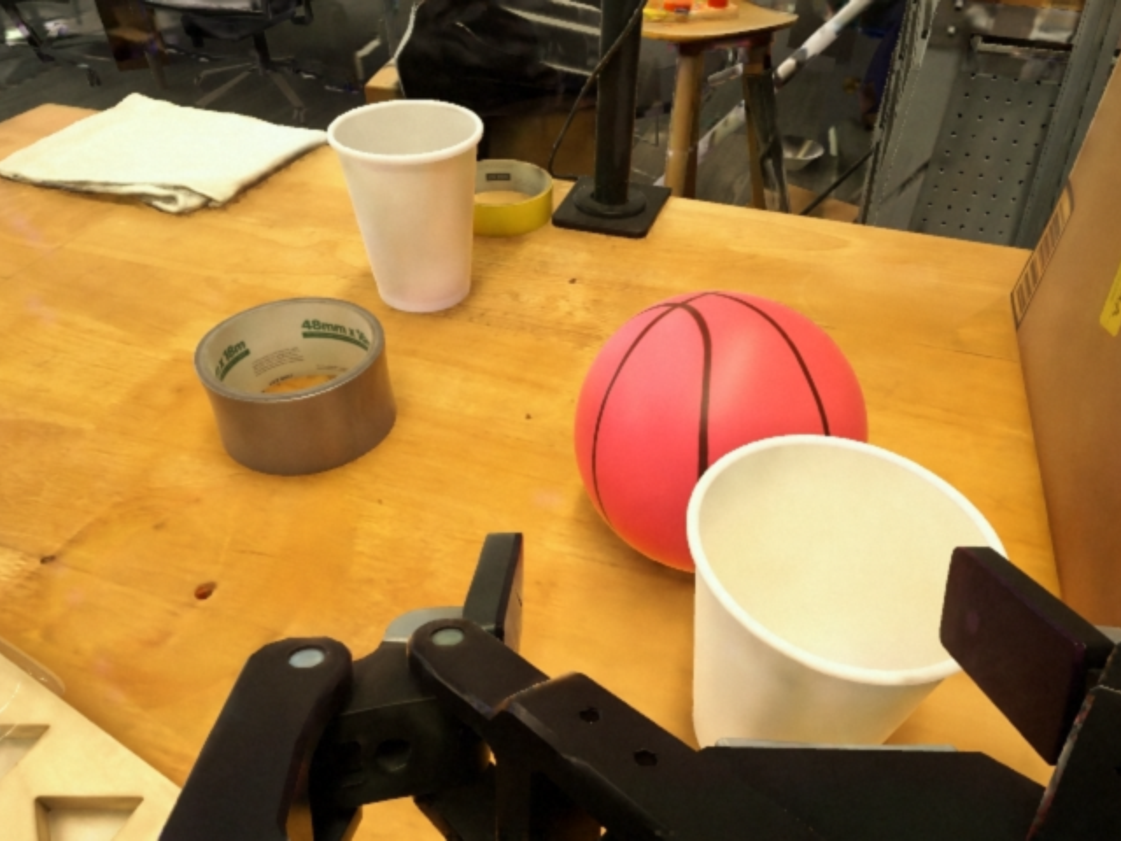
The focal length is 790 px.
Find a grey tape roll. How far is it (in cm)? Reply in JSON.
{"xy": [324, 438], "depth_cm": 37.9}
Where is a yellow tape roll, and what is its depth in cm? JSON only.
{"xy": [536, 214], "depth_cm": 57.7}
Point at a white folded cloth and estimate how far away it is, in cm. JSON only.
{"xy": [200, 149], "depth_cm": 64.8}
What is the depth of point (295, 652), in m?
0.11
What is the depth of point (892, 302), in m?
0.52
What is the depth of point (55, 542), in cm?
35.7
